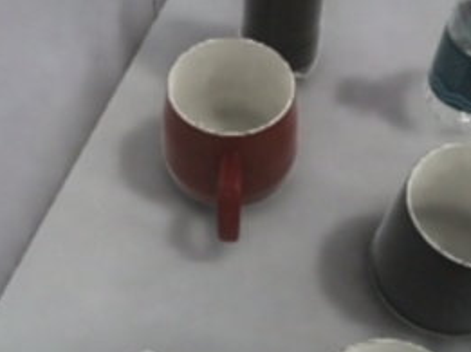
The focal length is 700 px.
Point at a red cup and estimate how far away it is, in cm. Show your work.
Pixel: (203, 147)
Opposite edges: (230, 38), (230, 243)
Apparent size = 243 - 38 = 205 px
Actual size ≈ 13.3 cm
Depth = focal length · actual size / apparent size = 700 · 13.3 / 205 = 45.4 cm
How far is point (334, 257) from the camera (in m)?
0.459
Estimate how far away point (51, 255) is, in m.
0.453
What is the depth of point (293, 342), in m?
0.427
